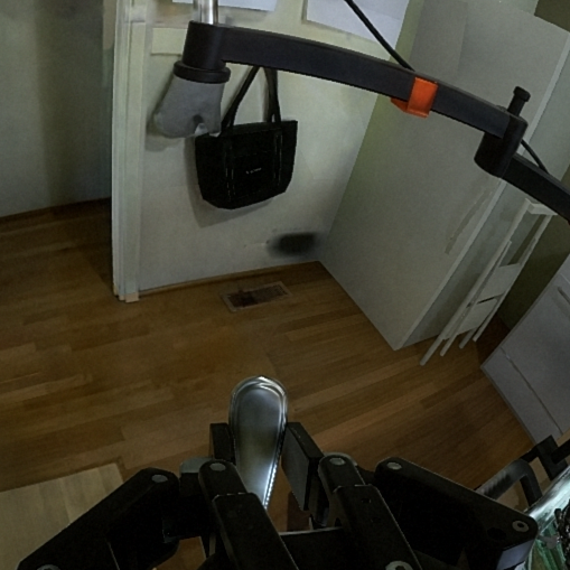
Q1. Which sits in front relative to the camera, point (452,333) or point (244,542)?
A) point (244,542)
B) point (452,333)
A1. A

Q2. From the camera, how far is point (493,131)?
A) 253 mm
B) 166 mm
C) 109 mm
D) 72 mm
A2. A

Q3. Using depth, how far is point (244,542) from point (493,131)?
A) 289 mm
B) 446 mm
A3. A

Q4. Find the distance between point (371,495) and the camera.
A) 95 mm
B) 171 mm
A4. A

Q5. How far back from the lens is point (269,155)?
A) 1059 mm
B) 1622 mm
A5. B

